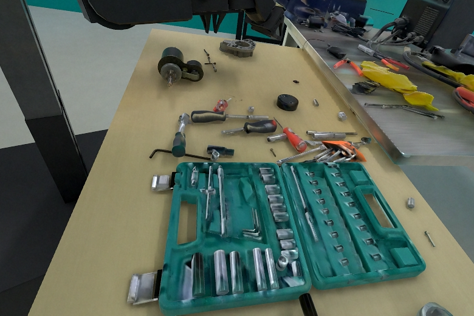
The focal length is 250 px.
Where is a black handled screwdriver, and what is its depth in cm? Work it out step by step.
Pixel: (205, 114)
Edges: (190, 116), (268, 116)
Apparent size = 268 - 190 = 78 px
Physical size ≈ 18.8 cm
Depth = focal length · physical size / apparent size = 250 · 18.8 / 78 = 60.3 cm
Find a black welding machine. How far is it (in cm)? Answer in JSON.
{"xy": [443, 16], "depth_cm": 118.3}
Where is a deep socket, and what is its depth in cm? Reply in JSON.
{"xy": [195, 258], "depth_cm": 32.5}
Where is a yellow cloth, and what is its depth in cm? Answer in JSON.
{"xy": [412, 95], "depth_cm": 78.9}
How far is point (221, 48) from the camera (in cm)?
94.6
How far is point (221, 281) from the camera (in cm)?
31.0
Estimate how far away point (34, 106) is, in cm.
64.6
